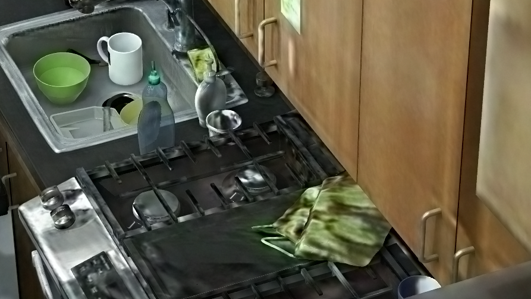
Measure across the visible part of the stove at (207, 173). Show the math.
True size ~ 48.1 cm
Edges: (98, 207), (303, 144)
Size in pixels = sqrt((303 - 98)**2 + (207 - 144)**2) = 214 px
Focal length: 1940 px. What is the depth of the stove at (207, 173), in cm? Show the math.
Distance = focal length * true size / size in pixels = 1940 * 48.1 / 214 = 436.0 cm
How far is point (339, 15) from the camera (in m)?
3.33
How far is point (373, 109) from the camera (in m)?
3.30
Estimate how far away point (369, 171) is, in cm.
337.7
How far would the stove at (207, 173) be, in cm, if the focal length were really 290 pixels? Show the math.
Distance = focal length * true size / size in pixels = 290 * 48.1 / 214 = 65.2 cm
